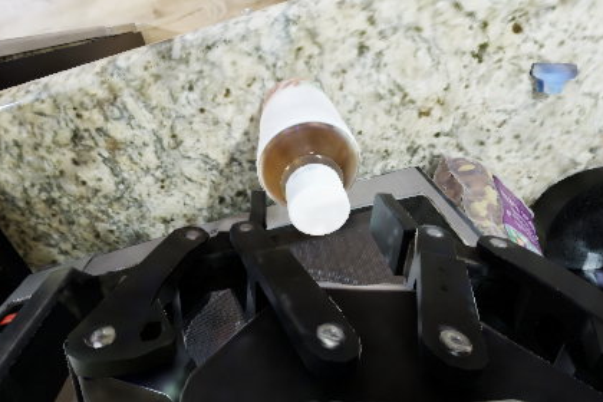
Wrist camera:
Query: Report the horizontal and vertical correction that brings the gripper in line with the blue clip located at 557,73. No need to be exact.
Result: 25 centimeters to the right / 5 centimeters up
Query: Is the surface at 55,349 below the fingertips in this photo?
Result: yes
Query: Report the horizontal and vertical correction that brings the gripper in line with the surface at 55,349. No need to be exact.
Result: 20 centimeters to the left / 16 centimeters down
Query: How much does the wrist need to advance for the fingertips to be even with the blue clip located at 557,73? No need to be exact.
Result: about 19 centimeters
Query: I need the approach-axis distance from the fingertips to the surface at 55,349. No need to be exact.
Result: about 6 centimeters
